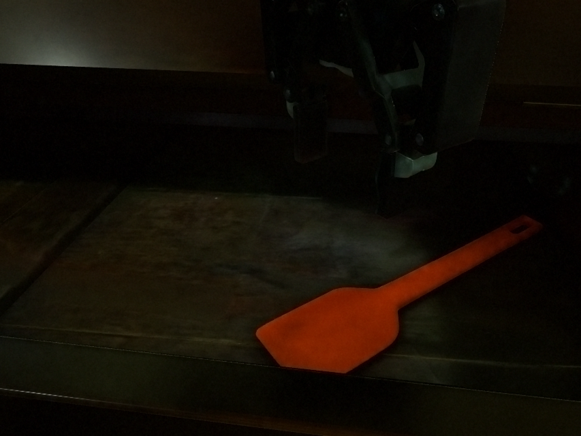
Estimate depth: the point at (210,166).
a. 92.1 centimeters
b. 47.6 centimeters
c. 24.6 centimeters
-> b
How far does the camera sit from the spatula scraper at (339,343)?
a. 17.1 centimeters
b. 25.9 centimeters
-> b
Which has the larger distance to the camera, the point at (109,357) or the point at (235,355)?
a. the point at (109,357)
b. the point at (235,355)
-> b
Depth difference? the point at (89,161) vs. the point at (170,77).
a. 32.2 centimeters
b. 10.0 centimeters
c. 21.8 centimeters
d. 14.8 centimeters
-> d
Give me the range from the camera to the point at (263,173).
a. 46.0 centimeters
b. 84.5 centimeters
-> a
